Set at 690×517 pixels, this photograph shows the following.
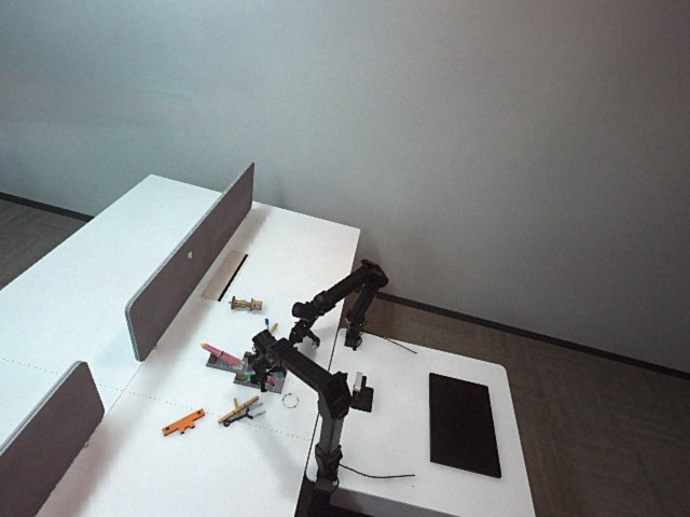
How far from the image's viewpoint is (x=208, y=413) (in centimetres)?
137.3

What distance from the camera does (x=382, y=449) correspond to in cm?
139.4

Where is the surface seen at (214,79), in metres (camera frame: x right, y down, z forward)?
(-0.776, -1.064, 2.261)

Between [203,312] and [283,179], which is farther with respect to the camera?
[283,179]

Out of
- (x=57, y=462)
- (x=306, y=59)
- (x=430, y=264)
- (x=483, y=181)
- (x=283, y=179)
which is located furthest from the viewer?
(x=430, y=264)

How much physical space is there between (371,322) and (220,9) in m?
2.19

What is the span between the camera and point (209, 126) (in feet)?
8.02

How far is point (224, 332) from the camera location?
1652mm

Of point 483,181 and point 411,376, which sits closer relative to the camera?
point 411,376

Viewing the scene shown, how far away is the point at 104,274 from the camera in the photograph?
1.76m

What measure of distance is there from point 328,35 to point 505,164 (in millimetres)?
1250

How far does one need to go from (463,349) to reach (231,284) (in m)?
1.84

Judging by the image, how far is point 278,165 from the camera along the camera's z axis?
2534 mm

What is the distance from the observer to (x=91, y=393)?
1.16 metres

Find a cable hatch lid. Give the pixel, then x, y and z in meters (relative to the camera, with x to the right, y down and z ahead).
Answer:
(221, 282), at (-0.605, 0.119, 1.871)

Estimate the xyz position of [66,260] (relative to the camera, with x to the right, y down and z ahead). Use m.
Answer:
(-1.301, 0.008, 1.781)

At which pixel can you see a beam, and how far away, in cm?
[181, 422], 131.3 cm

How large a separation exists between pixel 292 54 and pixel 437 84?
81.4 centimetres

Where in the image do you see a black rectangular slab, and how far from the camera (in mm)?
(453, 445), 1427 mm

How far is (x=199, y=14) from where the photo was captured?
2065 mm
